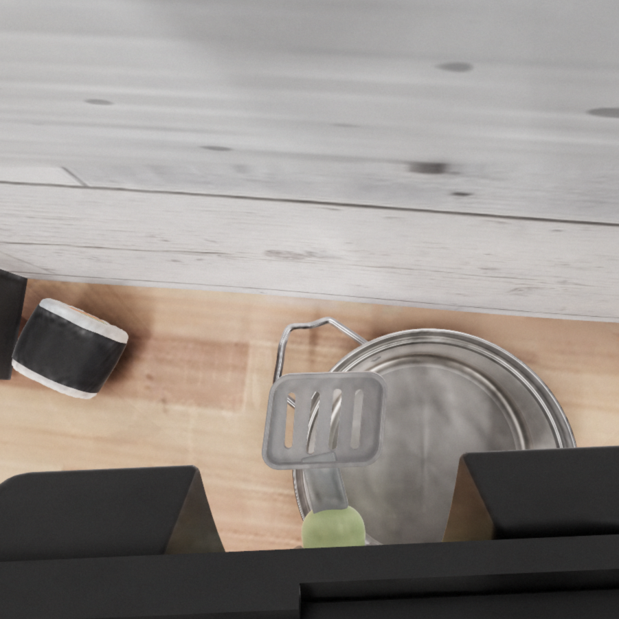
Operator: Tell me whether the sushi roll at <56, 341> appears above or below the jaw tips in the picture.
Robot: above
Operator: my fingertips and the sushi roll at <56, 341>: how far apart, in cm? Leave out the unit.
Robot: 12.6
